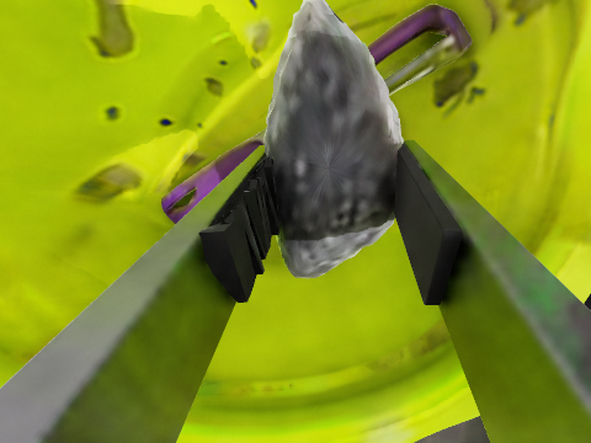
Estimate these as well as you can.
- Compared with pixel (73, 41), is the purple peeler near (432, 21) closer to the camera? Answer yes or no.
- yes
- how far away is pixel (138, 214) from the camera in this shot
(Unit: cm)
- Around 15.1 cm.
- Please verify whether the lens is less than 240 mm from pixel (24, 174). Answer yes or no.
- yes
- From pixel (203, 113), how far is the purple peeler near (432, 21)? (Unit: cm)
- Best guess: 13.7 cm.
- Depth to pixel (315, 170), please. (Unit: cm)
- Depth: 6.7 cm.
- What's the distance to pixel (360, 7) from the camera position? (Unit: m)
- 0.126 m or so.
